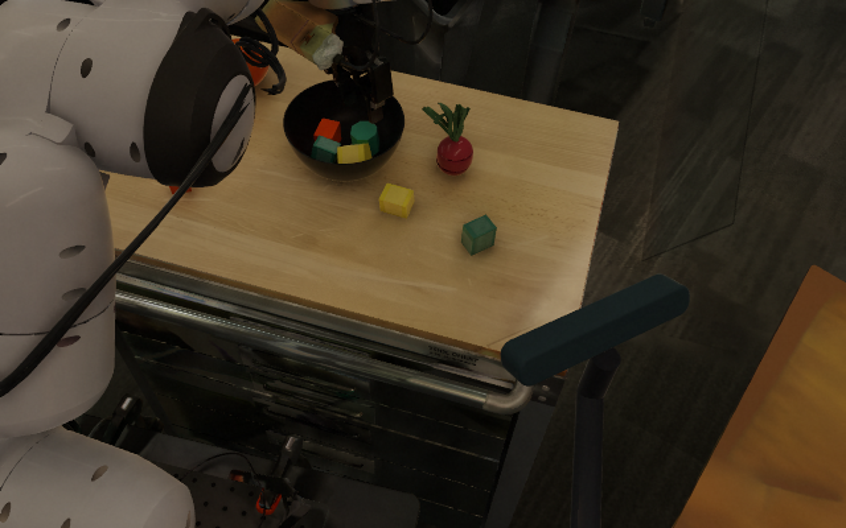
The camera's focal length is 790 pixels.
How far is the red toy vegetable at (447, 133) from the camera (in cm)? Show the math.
Actual size ≈ 7.5 cm
Opposite edges: (446, 105), (448, 159)
Apparent size = √((448 - 446)² + (159 - 105)²) = 54 px
Depth = focal length × actual size / apparent size = 790 × 7.5 / 54 = 109.7 cm
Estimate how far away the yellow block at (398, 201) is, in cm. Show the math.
Actual size ≈ 4.5 cm
Opposite edges: (380, 196), (412, 205)
Apparent size = √((412 - 380)² + (205 - 196)²) = 33 px
Depth = focal length × actual size / apparent size = 790 × 4.5 / 33 = 107.7 cm
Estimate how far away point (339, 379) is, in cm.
113.2
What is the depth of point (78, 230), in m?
0.489
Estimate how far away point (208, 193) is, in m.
1.108
